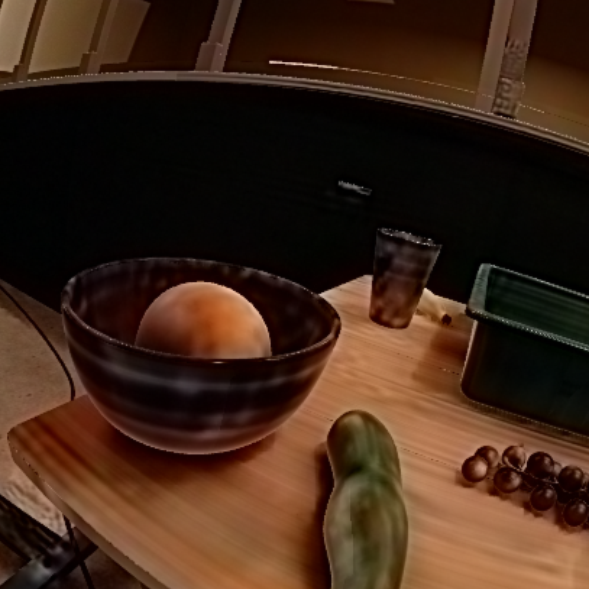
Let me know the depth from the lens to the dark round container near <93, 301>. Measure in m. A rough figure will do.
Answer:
around 0.22 m
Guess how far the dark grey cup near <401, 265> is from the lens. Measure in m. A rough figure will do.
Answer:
around 0.41 m
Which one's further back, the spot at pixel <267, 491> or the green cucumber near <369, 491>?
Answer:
the spot at pixel <267, 491>
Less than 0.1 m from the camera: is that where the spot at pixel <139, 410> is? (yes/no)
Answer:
no
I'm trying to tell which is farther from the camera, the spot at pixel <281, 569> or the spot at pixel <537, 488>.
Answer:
the spot at pixel <537, 488>
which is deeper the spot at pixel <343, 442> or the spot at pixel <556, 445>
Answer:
the spot at pixel <556, 445>
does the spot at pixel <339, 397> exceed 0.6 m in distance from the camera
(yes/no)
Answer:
no
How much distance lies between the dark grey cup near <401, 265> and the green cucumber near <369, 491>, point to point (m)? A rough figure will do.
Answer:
around 0.30 m
